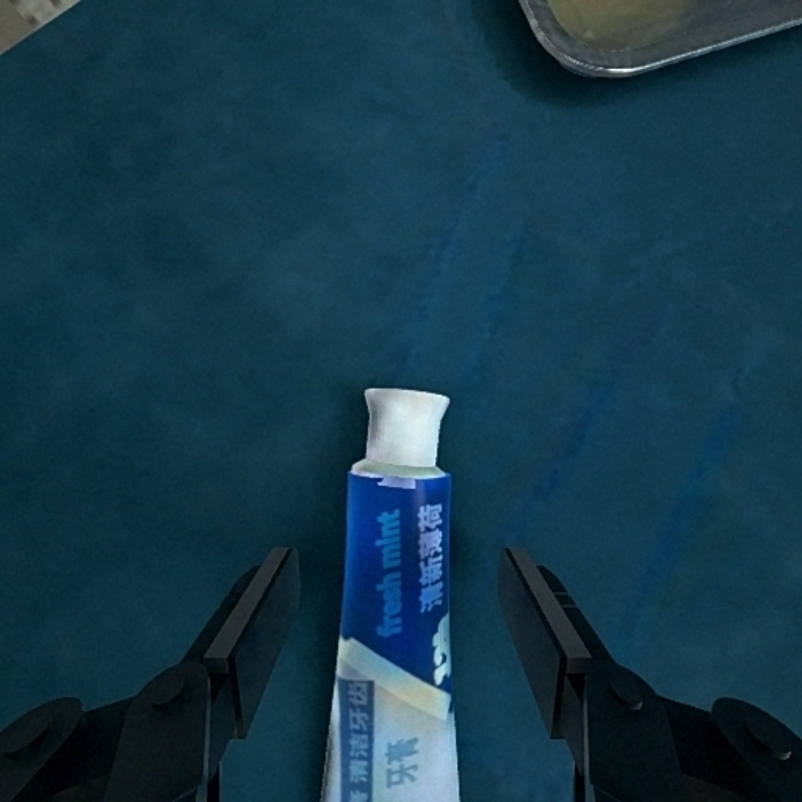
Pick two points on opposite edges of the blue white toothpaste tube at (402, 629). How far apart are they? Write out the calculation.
True size ≈ 3.6 cm
Edges: (340, 629), (449, 629)
Apparent size = 449 − 340 = 109 px
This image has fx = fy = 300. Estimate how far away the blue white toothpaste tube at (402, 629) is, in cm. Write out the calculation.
Depth = focal length × true size ÷ apparent size = 300 × 3.6 ÷ 109 = 9.9 cm
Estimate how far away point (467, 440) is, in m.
0.128
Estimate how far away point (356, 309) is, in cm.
13.5
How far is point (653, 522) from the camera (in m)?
0.125
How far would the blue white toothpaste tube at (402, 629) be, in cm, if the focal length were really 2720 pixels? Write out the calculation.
Depth = focal length × true size ÷ apparent size = 2720 × 3.6 ÷ 109 = 89.8 cm
